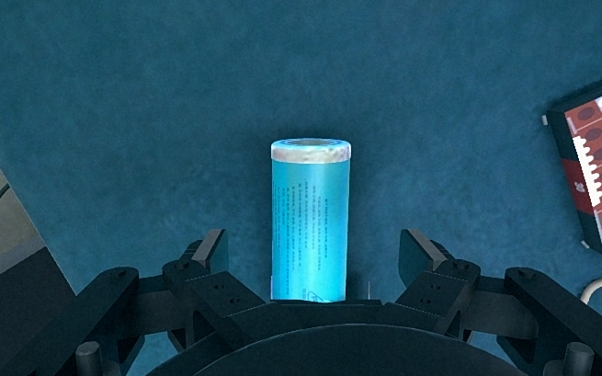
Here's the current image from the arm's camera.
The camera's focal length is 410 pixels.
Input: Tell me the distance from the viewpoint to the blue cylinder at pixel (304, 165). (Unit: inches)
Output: 8.5
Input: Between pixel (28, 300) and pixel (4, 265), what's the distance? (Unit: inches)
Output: 2.5
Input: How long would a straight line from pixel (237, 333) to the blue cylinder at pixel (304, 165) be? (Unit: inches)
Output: 5.4
